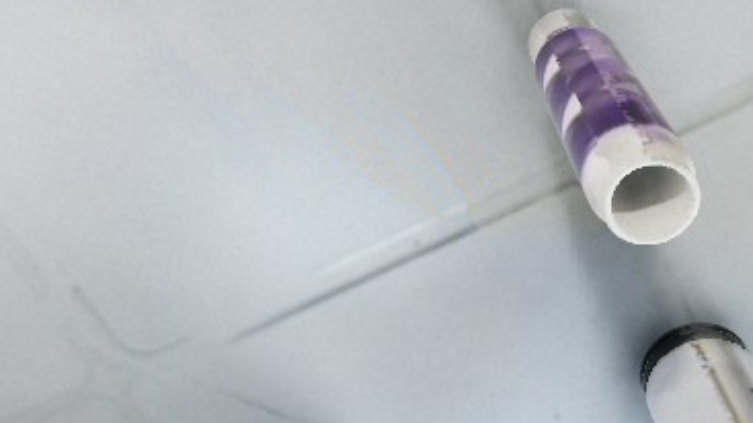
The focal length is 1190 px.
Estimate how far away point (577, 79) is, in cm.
16.0
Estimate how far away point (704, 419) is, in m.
0.19
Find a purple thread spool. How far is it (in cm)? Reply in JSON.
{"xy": [612, 99], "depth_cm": 15.0}
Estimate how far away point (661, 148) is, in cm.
13.8
